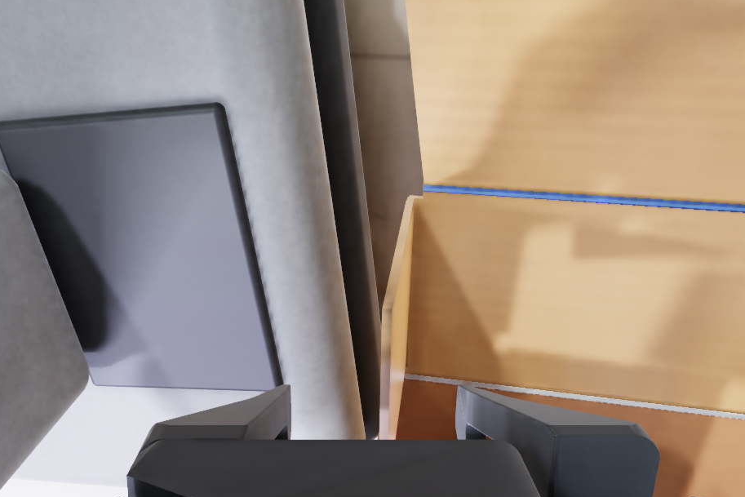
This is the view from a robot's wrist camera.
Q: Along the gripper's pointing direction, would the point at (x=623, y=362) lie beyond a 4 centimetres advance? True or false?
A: true
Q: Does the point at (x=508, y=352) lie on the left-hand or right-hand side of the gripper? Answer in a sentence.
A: Aligning the TCP with the point at (x=508, y=352) requires a shift to the right.
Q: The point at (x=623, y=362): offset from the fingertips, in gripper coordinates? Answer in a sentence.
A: In the end effector's own frame, reaching the point at (x=623, y=362) takes a move of 10.5 centimetres to the right, 1.5 centimetres down and 6.1 centimetres forward.
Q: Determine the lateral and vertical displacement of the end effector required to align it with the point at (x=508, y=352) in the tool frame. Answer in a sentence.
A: Aligning the claw with the point at (x=508, y=352) in the gripper frame takes 6.1 centimetres to the right and 1.5 centimetres down.
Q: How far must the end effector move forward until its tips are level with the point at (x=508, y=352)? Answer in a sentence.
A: For the fingertips to be even with the point at (x=508, y=352), the arm must advance 7.1 centimetres.
